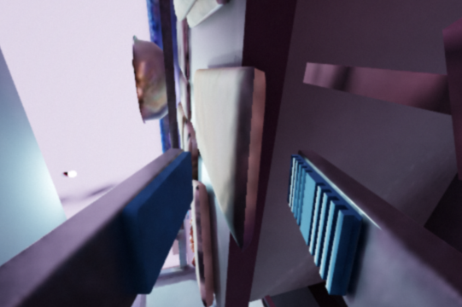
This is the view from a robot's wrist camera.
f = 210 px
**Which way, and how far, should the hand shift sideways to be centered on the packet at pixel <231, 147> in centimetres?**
left: 0.5

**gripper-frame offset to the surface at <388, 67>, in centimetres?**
right: 12.6; up: 5.5; forward: 11.7

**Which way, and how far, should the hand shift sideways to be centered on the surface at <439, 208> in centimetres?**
right: 29.4

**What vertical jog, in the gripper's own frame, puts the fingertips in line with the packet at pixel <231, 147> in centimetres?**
up: 0.7

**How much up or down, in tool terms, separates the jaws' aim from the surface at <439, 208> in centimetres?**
down: 12.6

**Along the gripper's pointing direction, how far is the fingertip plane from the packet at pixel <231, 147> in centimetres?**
2.3

